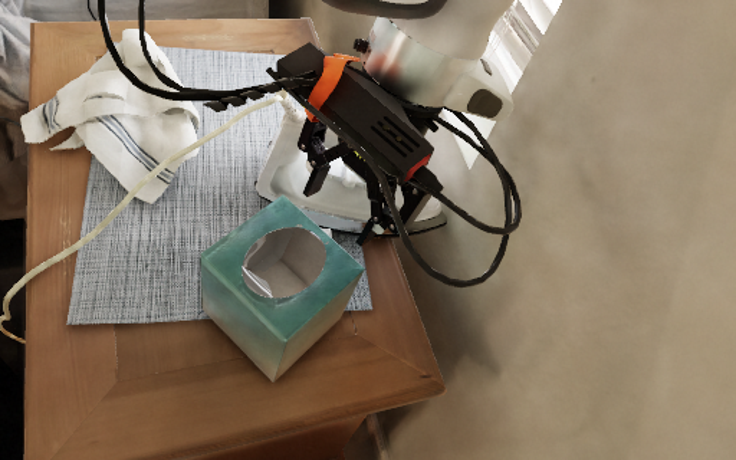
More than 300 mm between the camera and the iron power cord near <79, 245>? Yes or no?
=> yes
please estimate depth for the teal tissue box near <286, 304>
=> ~507 mm
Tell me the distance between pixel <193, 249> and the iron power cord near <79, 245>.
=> ~122 mm
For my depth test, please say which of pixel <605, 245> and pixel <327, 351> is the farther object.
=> pixel <327, 351>
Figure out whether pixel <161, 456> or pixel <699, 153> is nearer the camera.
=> pixel <699, 153>
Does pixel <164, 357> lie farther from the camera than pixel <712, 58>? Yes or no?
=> yes
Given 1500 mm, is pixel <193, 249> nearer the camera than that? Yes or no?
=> yes
